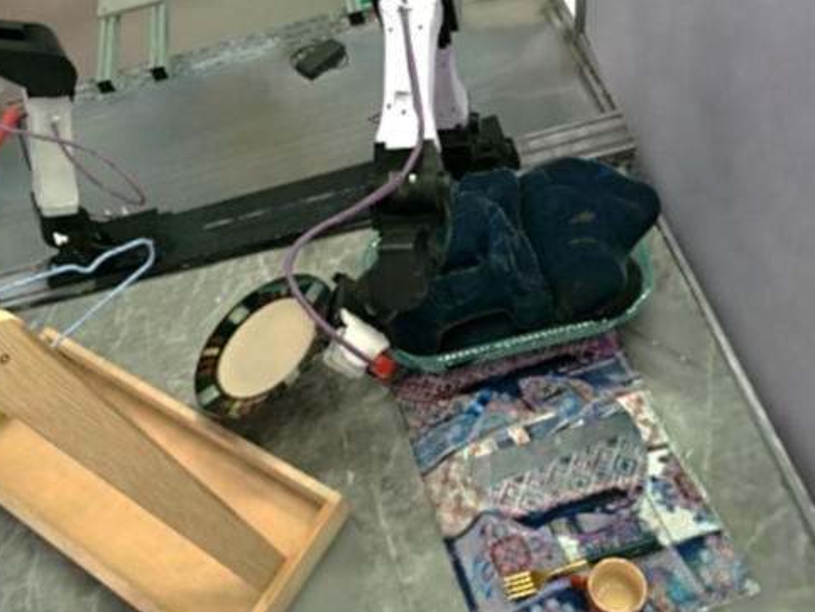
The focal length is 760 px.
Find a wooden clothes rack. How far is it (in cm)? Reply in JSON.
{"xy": [203, 487], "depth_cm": 70.1}
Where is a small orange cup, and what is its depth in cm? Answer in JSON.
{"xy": [623, 602], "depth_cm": 84.6}
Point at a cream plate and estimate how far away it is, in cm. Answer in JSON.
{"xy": [242, 364], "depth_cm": 103.1}
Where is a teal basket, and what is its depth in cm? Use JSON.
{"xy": [580, 328], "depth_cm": 94.3}
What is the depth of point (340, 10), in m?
1.57
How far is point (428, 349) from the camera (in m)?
1.00
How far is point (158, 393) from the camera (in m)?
1.06
